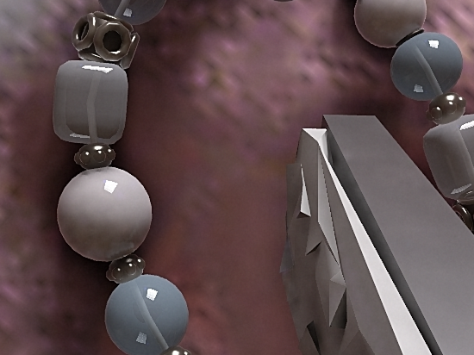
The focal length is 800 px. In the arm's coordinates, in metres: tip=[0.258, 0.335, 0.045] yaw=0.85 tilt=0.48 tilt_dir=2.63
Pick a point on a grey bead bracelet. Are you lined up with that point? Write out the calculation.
Grey bead bracelet: pixel (121, 211)
Spot straight below the gripper: (138, 196)
Offset right in the picture: about -0.001 m
Offset up in the picture: about -0.002 m
Picture right, in the arm's axes = (cos(yaw), sin(yaw)) = (cos(0.85), sin(0.85)) = (0.660, 0.751)
Picture up, in the arm's axes = (-sin(yaw), cos(yaw)) = (-0.751, 0.660)
Move = offset right * picture right + offset up * picture up = -0.001 * (0.660, 0.751) + (-0.002) * (-0.751, 0.660) = (0.001, -0.002) m
Target = tip + move = (0.258, 0.335) + (0.001, -0.002) = (0.259, 0.333) m
Length of the move = sqrt(0.001^2 + (-0.002)^2) = 0.002 m
Lined up (within 0.02 m)? 0.002 < 0.02, so yes
